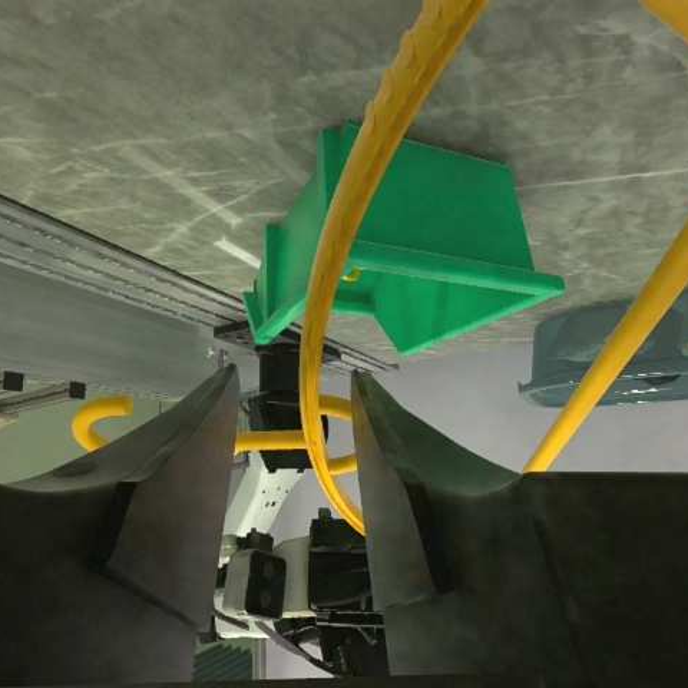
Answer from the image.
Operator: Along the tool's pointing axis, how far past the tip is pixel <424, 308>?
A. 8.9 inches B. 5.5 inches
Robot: B
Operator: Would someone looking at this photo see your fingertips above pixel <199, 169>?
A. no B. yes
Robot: A
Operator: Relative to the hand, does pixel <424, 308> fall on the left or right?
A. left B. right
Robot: B
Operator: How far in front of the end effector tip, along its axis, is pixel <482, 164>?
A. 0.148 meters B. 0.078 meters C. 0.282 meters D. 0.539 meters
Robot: A
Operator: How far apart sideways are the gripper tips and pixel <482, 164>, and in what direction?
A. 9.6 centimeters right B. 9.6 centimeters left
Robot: A
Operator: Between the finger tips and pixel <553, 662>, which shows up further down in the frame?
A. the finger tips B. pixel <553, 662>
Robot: B
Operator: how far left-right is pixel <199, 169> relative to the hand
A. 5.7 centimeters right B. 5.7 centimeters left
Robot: B
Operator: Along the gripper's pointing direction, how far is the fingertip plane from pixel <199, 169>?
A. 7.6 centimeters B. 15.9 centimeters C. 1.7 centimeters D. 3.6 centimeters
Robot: B
